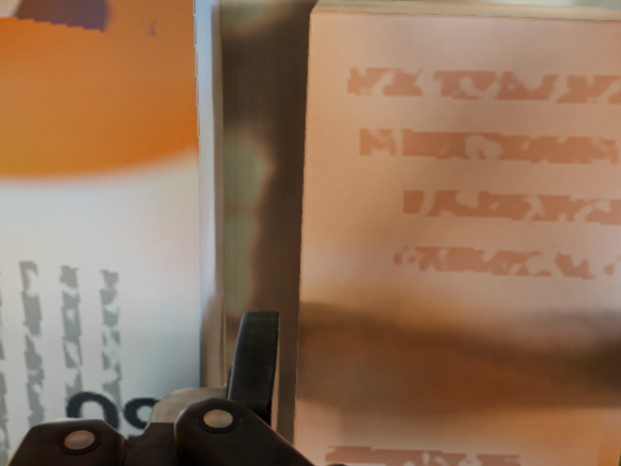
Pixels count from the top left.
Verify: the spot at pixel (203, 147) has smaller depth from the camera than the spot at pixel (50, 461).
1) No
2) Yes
1) No
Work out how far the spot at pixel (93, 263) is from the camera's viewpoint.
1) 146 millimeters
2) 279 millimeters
1) 146 millimeters
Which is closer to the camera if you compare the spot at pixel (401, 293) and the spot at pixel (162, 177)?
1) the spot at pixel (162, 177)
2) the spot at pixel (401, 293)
1) the spot at pixel (162, 177)
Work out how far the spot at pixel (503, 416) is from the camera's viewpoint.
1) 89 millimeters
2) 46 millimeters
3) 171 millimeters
3) 171 millimeters
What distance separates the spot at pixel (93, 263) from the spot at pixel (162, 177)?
21 millimeters
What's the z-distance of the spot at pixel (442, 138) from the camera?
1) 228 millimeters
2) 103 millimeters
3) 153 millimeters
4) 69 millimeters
3) 153 millimeters
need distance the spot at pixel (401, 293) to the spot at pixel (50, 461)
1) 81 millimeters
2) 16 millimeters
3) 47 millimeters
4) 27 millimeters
1) 81 millimeters
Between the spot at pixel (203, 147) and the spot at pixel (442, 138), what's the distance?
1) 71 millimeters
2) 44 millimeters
2) 44 millimeters
